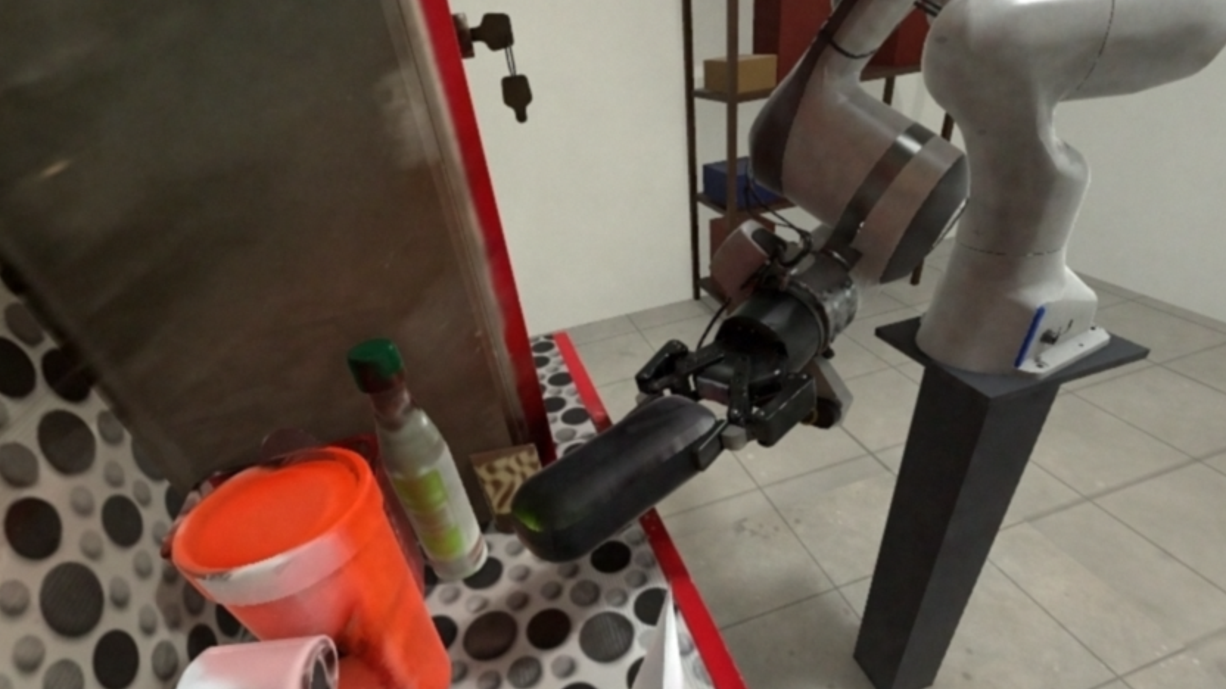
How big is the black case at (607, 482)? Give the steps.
Physical size ≈ 16.3 cm
Opposite edges: (520, 541), (714, 412)
Size in pixels = √((714 − 520)² + (541 − 412)²) = 233 px
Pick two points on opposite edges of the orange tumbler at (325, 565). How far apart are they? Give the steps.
Physical size ≈ 20.4 cm
Opposite edges: (230, 478), (450, 678)
Size in pixels = √((450 − 230)² + (678 − 478)²) = 297 px
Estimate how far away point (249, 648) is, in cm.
27.0
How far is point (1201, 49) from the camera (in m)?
0.48
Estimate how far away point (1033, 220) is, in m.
0.57
